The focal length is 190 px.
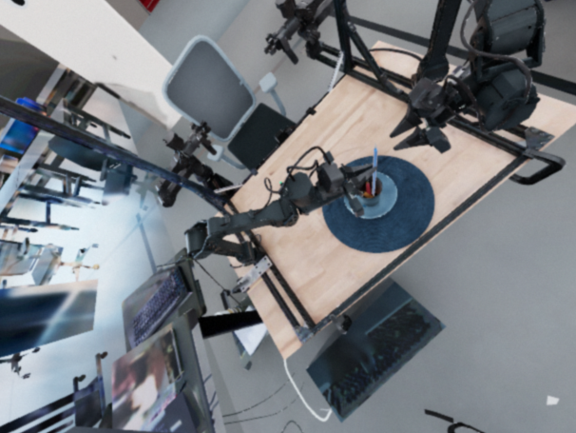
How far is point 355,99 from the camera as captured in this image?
847 mm

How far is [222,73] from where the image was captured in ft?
4.289

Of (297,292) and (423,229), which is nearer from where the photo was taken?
(423,229)

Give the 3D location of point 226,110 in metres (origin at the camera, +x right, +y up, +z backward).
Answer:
(-0.470, 0.815, -1.457)

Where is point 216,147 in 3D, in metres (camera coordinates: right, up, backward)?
(-0.501, 0.489, -1.330)

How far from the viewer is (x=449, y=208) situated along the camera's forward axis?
24.37 inches

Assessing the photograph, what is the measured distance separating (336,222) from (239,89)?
129.7cm

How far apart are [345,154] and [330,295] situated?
22.35 inches

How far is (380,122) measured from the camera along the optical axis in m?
0.775

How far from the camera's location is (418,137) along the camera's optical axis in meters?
0.443

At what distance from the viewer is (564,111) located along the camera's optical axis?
0.560m

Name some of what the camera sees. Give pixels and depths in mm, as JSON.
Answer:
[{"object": "keyboard", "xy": [157, 318], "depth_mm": 926}]

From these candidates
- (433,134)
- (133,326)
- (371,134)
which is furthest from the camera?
(133,326)

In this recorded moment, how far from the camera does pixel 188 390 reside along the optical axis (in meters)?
0.663

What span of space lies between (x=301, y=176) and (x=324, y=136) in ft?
1.804

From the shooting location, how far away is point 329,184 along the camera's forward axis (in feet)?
1.378

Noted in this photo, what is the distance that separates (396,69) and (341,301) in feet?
3.157

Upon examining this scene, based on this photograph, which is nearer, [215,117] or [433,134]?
[433,134]
